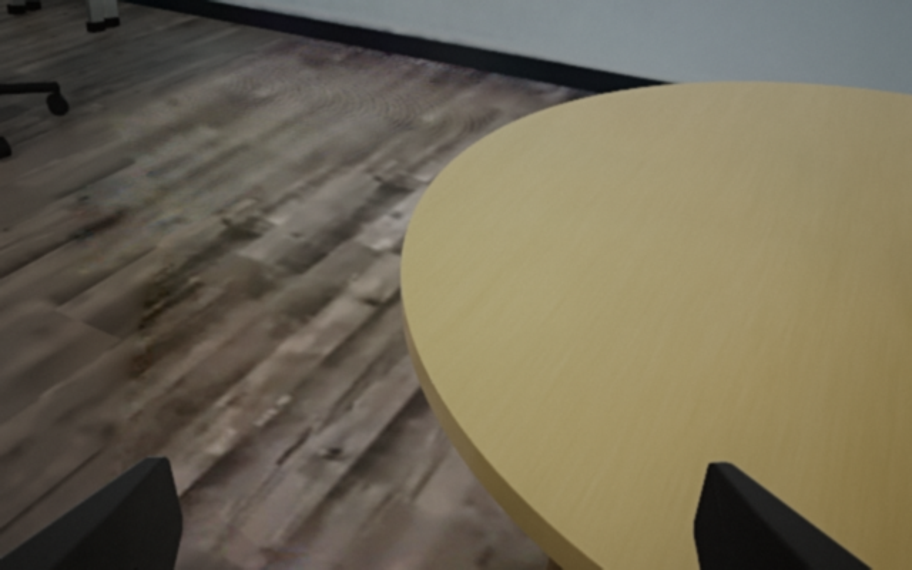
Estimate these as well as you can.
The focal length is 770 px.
In order to align with the spot at pixel x=773, y=258, should the arm translate left or right?
=> right
In order to align with the spot at pixel x=859, y=443, should the arm translate left or right?
=> right
In order to align with the spot at pixel x=614, y=503, should the arm translate left or right?
=> right
Quick check: fingertips to the spot at pixel x=773, y=258, along the approach axis, how far in cm? A rough figure will do.
=> 32
Is the gripper going to be short of the spot at pixel x=614, y=503 even after moving 30 cm in the direction it points?
=> no
